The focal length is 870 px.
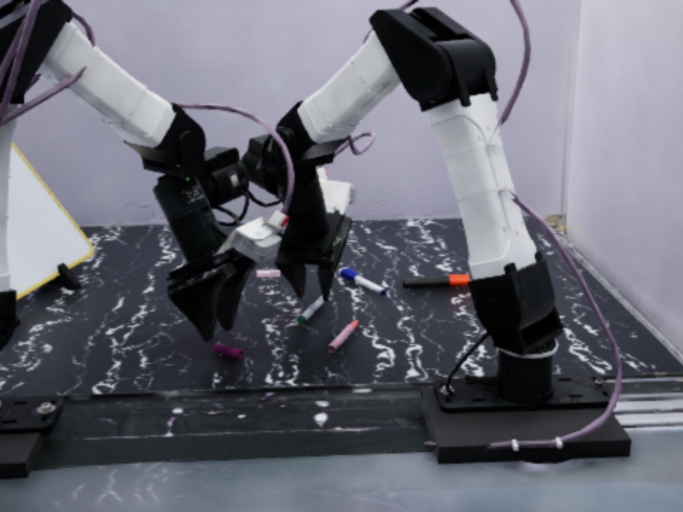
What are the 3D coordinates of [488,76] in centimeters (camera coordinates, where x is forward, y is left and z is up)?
(93.9, -16.1, 19.7)

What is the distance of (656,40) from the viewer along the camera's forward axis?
1.200m

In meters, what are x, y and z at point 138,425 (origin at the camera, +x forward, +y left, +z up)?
(0.969, 0.225, -0.189)

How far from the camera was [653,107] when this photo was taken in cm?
123.0

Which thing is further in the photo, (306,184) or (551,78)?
(551,78)

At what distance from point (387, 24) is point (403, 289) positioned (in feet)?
1.725

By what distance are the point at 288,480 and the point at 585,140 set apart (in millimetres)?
967

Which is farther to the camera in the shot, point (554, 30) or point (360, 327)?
point (554, 30)

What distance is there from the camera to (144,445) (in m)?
0.924

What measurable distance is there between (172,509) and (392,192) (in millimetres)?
1003

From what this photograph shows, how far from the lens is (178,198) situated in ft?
3.520

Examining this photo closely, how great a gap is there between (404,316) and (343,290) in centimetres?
13.7

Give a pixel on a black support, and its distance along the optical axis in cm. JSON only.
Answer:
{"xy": [64, 275], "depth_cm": 135.4}

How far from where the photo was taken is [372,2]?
1.587m

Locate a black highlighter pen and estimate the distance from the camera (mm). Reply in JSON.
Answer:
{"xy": [424, 283], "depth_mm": 1358}

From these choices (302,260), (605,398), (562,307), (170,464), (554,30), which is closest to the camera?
(170,464)

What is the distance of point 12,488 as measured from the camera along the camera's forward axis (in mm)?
853

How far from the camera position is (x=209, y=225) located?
42.69 inches

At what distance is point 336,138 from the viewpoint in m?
1.103
